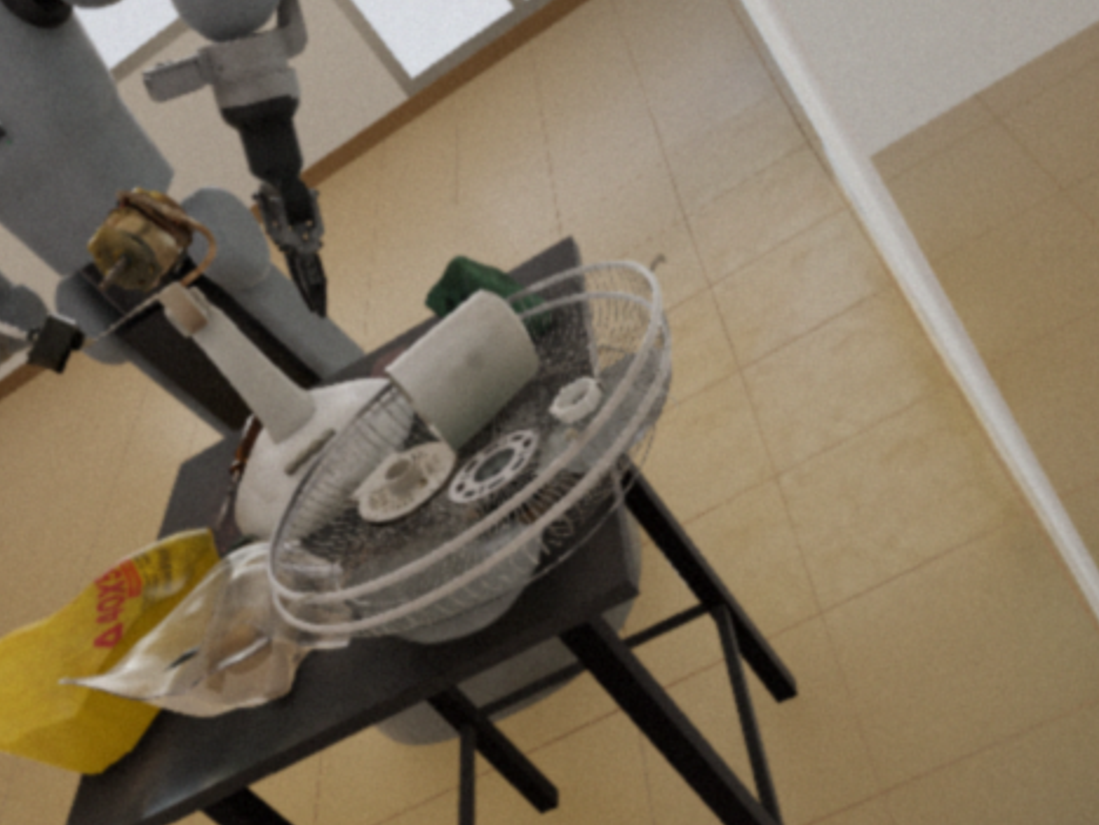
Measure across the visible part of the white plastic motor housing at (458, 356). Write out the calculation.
Physical span ≈ 9.5 cm
Endpoints: (434, 327), (502, 406)
Span in pixels = √((502 - 434)² + (406 - 327)²) = 104 px
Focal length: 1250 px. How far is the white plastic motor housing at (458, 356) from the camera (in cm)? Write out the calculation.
Depth = focal length × physical span / span in pixels = 1250 × 9.5 / 104 = 114.2 cm
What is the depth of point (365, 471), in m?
1.273
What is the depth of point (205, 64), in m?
1.055
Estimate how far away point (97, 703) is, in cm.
113.4
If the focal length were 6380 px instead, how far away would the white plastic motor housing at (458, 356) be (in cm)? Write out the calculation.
Depth = focal length × physical span / span in pixels = 6380 × 9.5 / 104 = 582.8 cm
